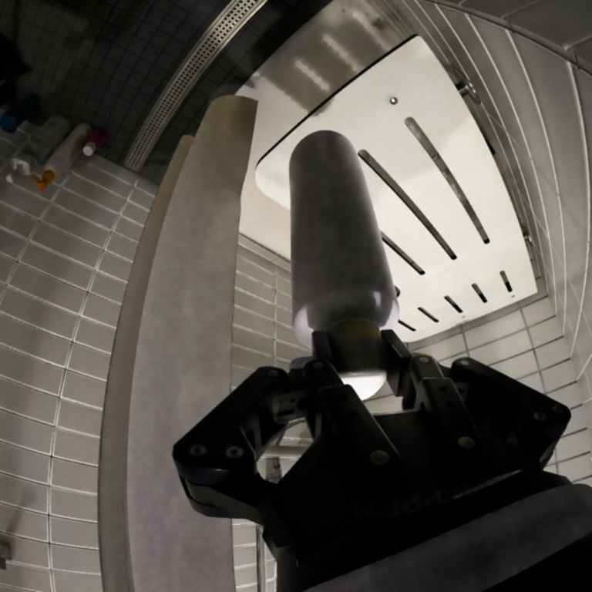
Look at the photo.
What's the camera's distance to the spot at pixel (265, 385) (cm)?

The spot at pixel (265, 385) sits about 10.7 cm away.

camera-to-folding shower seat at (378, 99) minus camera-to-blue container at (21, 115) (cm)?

Looks like -21.3 cm.

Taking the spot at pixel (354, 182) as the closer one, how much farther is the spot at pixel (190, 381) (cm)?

Just about 11.1 cm.

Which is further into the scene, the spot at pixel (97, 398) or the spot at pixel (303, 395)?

Probably the spot at pixel (97, 398).

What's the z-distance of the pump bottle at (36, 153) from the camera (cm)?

About 58.8 cm from the camera.

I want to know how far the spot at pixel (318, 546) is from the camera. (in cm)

Somewhere near 4.6 cm.

